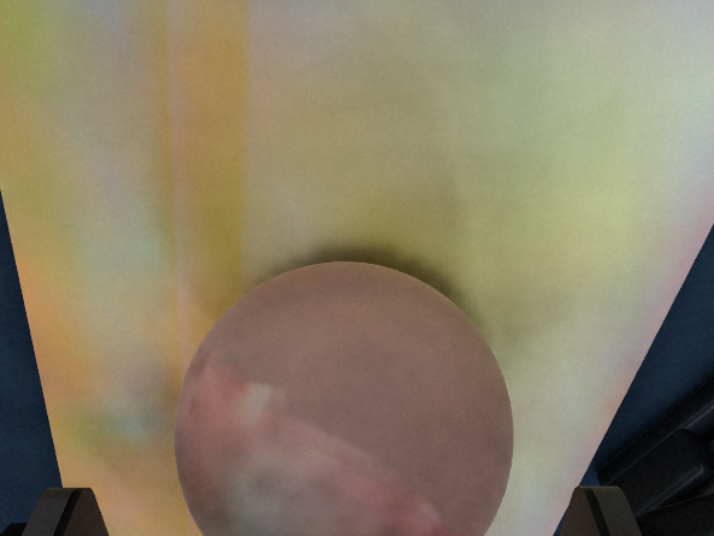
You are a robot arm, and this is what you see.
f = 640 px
Between the pink ball located at (311, 457) and point (229, 281), the distance is 6 cm.
The image puts point (229, 281) at a depth of 14 cm.
Straight-line distance, point (1, 488) to point (7, 307): 7 cm.
Of the pink ball located at (311, 457) and point (667, 218), the camera is closer to the pink ball located at (311, 457).
A string stretched from point (58, 492) to point (667, 218) would measure 13 cm.
Point (319, 171) lies at roughly 13 cm from the camera.
